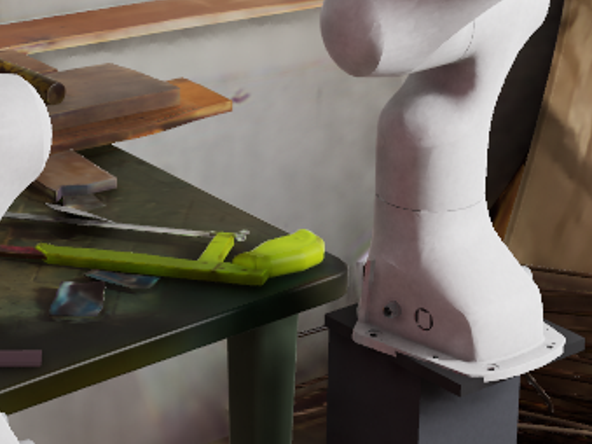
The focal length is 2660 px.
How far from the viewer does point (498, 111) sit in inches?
163.98

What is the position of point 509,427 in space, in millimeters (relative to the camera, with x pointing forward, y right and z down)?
(2760, 220, 212)

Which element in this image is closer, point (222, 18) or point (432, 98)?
point (432, 98)

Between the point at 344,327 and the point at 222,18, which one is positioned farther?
the point at 222,18

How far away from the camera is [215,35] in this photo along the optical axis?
3720 millimetres

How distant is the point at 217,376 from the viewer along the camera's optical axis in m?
3.951

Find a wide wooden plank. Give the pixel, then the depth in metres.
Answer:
(98, 102), 3.146 metres

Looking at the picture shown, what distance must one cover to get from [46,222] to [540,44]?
1.421 metres

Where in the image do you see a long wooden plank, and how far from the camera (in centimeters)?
[131,18], 352.1 centimeters

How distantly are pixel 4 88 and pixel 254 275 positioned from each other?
24.30 inches

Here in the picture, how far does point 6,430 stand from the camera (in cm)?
230.1

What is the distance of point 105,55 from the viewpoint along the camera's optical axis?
359.7 cm

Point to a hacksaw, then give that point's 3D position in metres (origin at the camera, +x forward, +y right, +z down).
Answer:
(276, 256), at (2.815, -0.020, 0.036)

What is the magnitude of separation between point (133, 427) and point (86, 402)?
10.8cm

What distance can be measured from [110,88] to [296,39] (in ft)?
2.197

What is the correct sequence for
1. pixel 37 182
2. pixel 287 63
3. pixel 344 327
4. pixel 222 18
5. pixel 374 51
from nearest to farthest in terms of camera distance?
pixel 374 51
pixel 344 327
pixel 37 182
pixel 222 18
pixel 287 63

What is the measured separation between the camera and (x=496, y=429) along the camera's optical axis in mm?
2747

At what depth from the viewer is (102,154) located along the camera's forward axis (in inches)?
123.58

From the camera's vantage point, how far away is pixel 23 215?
9.645 ft

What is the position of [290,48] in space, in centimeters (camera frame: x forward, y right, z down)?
(382.5, -0.7, -25.0)
